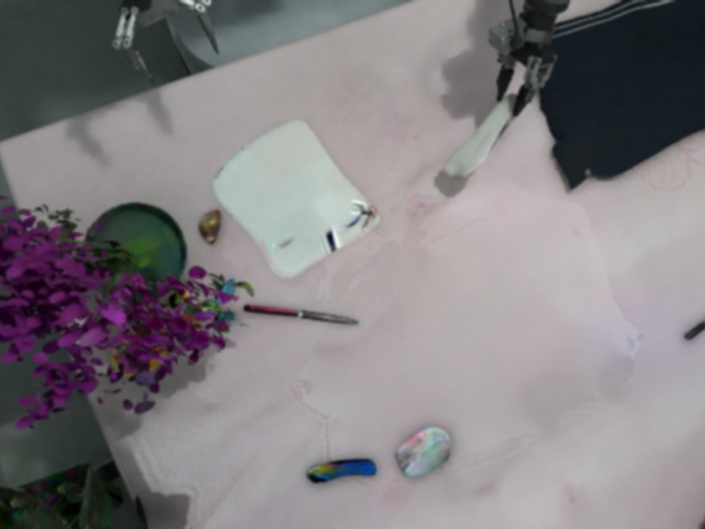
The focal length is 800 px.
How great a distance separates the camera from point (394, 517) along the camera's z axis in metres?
1.330

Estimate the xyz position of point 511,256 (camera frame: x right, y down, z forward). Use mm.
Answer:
(283, -14, 1417)

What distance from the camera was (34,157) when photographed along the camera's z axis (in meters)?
1.409

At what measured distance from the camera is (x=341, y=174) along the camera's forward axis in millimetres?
1417

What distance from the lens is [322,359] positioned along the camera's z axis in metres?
1.383

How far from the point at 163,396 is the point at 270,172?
43.0 centimetres

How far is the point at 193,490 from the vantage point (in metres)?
1.343

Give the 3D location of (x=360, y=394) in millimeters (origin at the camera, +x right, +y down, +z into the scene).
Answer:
(14, 224, 1375)

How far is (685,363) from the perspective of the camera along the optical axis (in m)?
1.404

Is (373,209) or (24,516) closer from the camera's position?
(24,516)

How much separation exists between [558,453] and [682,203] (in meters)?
0.496

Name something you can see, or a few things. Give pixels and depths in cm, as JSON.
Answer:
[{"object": "brown trinket", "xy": [213, 224], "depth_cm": 139.3}, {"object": "long off-white slab", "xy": [461, 159], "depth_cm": 134.8}, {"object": "blue trinket", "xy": [320, 470], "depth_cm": 133.4}, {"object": "pearly trinket", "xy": [411, 457], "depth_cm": 134.4}, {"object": "leafy plant", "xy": [96, 513], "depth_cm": 124.5}, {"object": "purple flower vase", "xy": [143, 256], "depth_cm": 131.5}]

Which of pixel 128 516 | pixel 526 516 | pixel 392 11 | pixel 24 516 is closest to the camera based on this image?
pixel 24 516

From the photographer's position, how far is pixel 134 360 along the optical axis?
1126 mm

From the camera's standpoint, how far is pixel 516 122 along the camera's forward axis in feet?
4.720

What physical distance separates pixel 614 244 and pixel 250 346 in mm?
667

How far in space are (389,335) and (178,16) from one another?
843 mm

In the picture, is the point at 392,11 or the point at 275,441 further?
the point at 392,11
